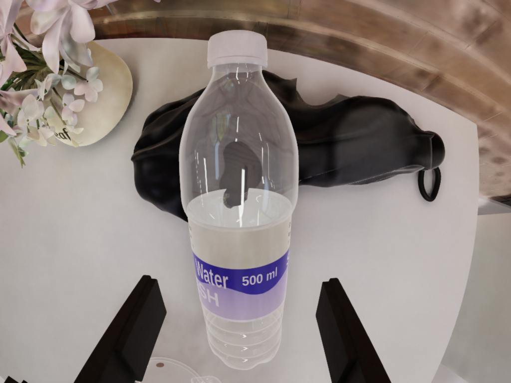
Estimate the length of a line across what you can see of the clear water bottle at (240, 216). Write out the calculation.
Physical size ~ 5.3 cm
Opposite edges: (187, 216), (291, 216)
Size in the image = 291 - 187 = 104 px
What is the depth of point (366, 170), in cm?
17.4
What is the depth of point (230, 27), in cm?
25.3
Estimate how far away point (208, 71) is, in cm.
24.0
